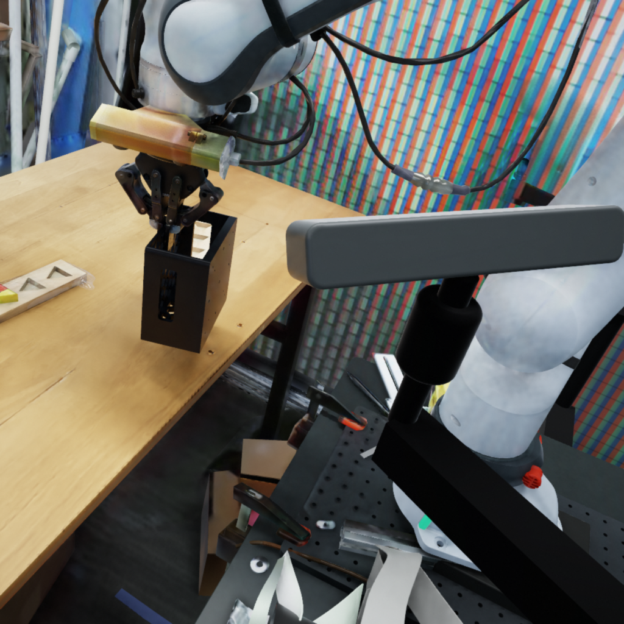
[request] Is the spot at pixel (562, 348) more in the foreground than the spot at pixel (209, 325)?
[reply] yes
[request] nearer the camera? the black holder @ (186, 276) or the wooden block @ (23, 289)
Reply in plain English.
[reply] That's the black holder.
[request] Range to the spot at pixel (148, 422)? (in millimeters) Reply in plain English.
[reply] Estimated at 729 millimeters.
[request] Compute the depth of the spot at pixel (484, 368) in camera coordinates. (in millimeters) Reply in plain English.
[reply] Around 657 millimeters.
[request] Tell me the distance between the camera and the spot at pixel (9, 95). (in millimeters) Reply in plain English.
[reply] Close to 1767 millimeters.
